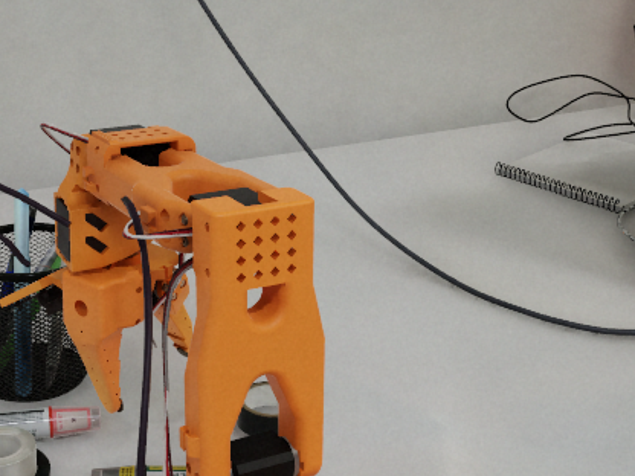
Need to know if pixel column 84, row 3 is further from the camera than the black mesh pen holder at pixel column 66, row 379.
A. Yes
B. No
A

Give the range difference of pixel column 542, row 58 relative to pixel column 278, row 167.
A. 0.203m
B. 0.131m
A

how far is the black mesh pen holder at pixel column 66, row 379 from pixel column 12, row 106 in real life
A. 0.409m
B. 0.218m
A

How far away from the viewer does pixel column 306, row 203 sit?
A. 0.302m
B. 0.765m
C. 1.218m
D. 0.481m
D

